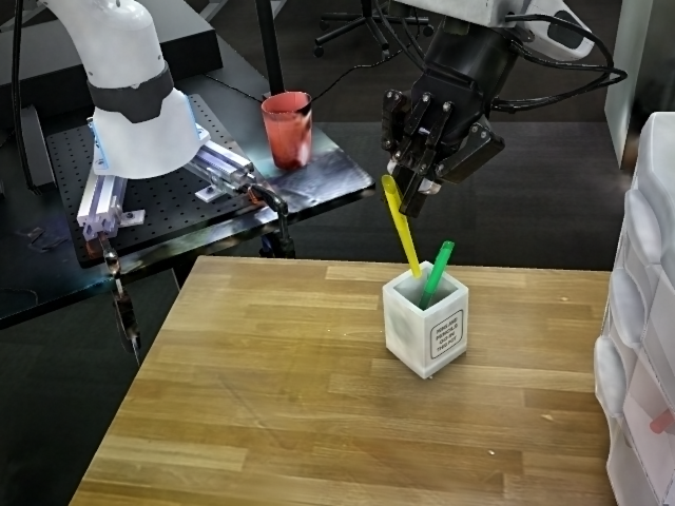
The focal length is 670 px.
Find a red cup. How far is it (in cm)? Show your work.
Position in the image: (296, 138)
Opposite edges: (286, 92), (286, 169)
Size in pixels = 169 - 92 = 77 px
True size ≈ 12.9 cm
Depth = focal length · true size / size in pixels = 670 · 12.9 / 77 = 112.2 cm
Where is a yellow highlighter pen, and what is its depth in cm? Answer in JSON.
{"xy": [408, 246], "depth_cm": 65.3}
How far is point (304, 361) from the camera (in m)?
0.783
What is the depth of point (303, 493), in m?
0.648
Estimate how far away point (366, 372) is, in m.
0.760
